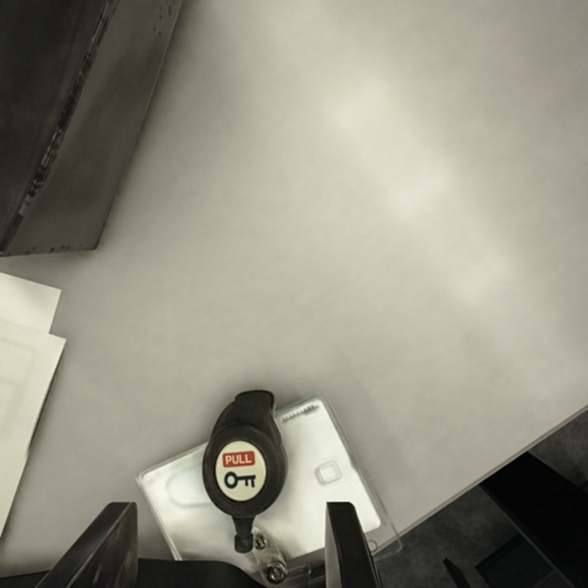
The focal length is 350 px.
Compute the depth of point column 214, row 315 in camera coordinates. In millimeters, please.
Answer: Approx. 147 mm
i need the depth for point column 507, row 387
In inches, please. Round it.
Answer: Approx. 6 in
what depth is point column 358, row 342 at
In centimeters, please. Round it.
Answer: Approx. 15 cm
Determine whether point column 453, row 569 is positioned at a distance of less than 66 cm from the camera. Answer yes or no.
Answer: Yes
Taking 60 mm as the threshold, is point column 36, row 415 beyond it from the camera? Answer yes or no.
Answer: Yes
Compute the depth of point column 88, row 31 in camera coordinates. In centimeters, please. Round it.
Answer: Approx. 9 cm
